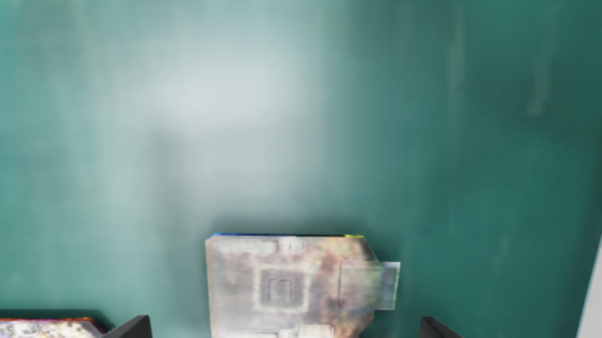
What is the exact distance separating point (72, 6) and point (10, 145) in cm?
4.7

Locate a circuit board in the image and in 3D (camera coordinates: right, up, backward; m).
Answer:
(308, 300), at (0.003, -0.044, -0.118)

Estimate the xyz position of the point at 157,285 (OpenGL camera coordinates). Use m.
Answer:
(-0.049, -0.040, -0.122)

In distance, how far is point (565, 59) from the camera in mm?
100

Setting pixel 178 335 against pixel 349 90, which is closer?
pixel 349 90

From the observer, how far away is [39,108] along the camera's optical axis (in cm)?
10.3

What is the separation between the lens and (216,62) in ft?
0.326

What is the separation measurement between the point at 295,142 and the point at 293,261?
38mm

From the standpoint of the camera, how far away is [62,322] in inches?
4.75

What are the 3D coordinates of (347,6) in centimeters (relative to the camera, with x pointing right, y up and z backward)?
(1.2, 4.4, -9.5)

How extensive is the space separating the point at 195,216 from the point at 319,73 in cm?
5.9

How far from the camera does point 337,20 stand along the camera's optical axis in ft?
0.315

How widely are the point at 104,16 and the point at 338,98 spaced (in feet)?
0.220

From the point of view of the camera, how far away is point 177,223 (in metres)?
0.115

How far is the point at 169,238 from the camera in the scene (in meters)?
0.116

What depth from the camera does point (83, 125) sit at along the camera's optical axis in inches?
4.12

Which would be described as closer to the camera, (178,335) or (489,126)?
(489,126)
